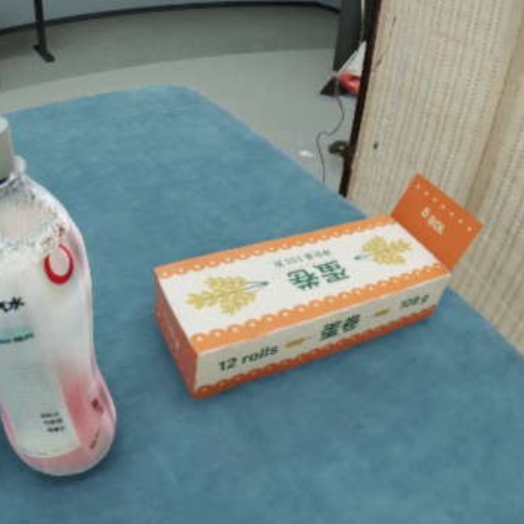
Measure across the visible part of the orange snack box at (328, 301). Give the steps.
Actual span: about 9.8 cm
Opposite edges: (304, 233), (346, 348)
Span in the image = sqrt((346 - 304)^2 + (348 - 233)^2) = 122 px
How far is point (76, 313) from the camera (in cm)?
19.5
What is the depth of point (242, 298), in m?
0.328
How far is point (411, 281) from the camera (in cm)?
34.5
